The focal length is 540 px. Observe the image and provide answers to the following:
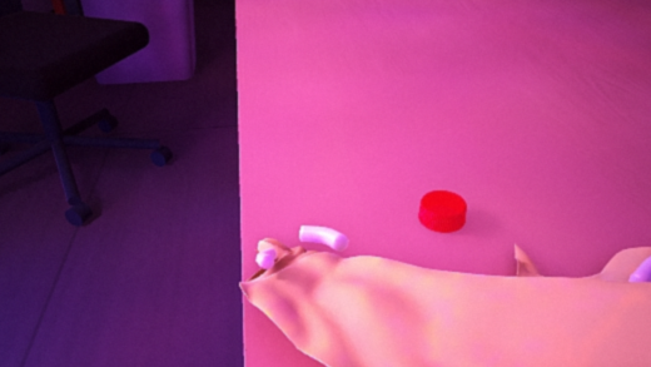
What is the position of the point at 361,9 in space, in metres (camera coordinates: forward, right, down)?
(0.788, 0.052, -0.254)

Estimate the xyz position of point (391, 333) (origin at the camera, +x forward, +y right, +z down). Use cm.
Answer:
(23.2, 2.8, 6.4)

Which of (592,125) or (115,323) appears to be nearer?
(592,125)

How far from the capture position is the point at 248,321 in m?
0.29

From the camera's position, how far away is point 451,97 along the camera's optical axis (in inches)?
20.78

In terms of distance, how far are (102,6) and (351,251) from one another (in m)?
2.30

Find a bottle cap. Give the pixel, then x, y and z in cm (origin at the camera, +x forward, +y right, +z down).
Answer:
(433, 208), at (35.1, 7.0, 1.6)

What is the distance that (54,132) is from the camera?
1.75m

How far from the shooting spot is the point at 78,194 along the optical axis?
159.6cm

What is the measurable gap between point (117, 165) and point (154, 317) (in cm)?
76.1

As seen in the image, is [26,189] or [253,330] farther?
[26,189]

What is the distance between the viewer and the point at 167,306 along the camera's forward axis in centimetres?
134.3

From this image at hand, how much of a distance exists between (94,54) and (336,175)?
1.33 metres

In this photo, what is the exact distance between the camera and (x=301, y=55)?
24.69 inches

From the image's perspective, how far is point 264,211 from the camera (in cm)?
37.4

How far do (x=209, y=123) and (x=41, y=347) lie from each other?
3.633 ft

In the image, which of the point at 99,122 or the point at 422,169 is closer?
the point at 422,169

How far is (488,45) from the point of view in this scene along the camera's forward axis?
65.3 cm
